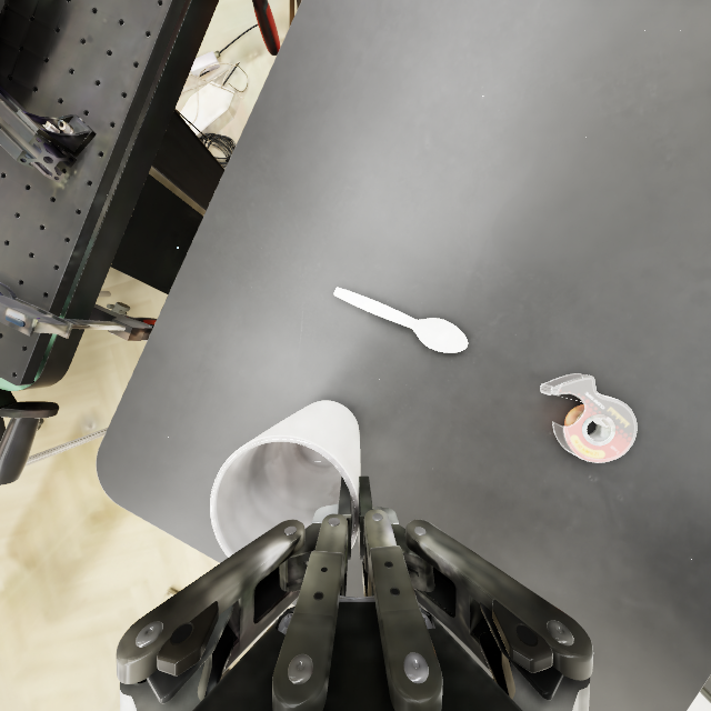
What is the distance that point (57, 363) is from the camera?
10.88 inches

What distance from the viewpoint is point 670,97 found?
241 millimetres

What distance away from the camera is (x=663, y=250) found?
0.246 metres

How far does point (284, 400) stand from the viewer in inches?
10.88

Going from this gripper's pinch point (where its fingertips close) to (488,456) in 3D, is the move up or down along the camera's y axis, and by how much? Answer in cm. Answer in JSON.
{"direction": "down", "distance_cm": 2.1}

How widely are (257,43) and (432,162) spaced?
4.515ft

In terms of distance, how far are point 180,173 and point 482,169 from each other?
411 millimetres

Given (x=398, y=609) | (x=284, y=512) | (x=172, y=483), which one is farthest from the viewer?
(x=172, y=483)

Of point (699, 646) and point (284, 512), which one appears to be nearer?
point (284, 512)

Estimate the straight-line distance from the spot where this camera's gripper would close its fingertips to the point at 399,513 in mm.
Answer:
153

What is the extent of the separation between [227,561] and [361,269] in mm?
247

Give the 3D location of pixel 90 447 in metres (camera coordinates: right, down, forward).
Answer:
(-1.179, 0.408, 1.113)

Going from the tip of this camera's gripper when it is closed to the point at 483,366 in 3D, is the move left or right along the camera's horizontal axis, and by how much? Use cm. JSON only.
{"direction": "right", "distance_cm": 13.4}

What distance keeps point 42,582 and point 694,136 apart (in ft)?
7.716

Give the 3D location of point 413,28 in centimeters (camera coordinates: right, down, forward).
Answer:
(5.9, -33.3, 25.4)

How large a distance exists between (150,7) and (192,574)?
1.643 meters

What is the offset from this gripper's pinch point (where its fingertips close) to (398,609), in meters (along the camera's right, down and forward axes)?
(0.011, -0.017, -0.089)

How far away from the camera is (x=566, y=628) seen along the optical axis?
6.9cm

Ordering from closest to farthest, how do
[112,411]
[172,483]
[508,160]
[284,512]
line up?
[284,512] → [508,160] → [172,483] → [112,411]

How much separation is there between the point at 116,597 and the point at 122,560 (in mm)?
177

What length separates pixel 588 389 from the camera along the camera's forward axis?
0.788 feet

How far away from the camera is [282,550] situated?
9.6cm

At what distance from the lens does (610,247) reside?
249mm

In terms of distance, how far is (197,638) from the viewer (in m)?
0.067

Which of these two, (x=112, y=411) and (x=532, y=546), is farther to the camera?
(x=112, y=411)

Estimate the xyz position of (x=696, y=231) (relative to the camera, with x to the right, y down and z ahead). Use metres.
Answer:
(0.332, -0.121, 0.244)
